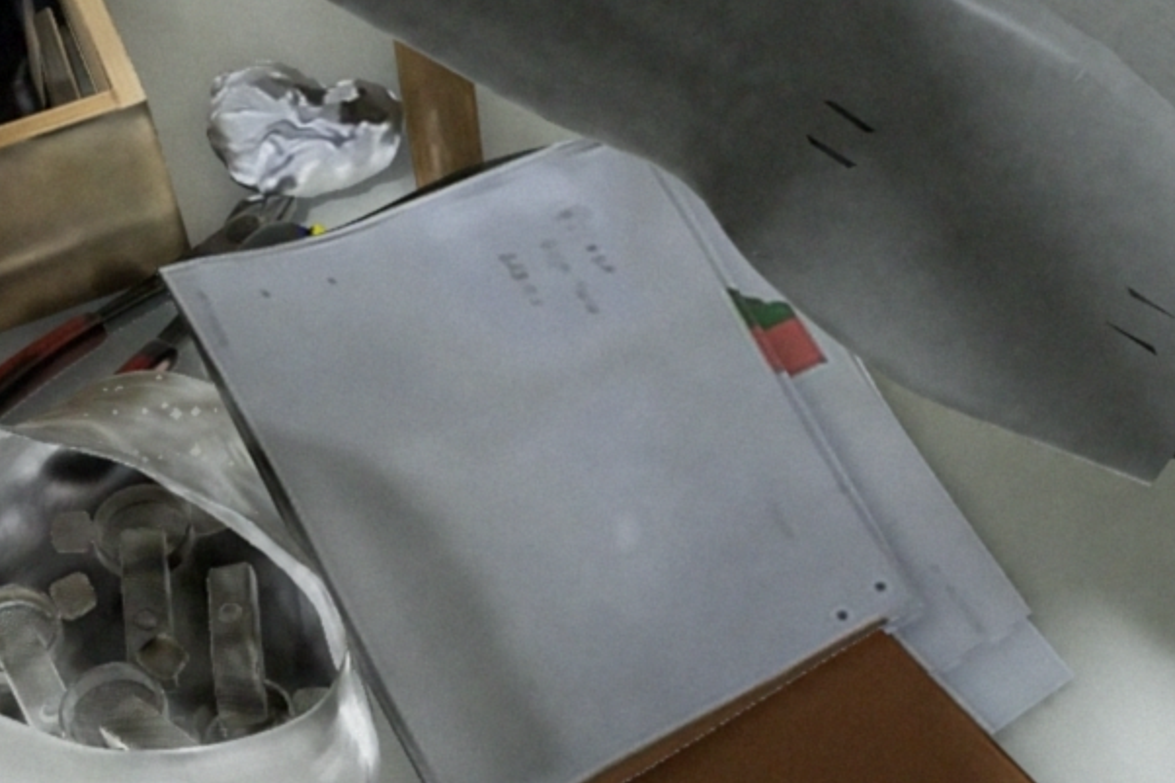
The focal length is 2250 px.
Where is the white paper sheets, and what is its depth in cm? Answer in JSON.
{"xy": [453, 381], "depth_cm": 75.3}
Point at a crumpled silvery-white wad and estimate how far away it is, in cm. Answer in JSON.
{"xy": [326, 133], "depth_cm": 85.2}
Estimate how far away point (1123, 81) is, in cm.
45.3
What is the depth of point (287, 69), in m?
0.878
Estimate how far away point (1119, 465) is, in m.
0.485
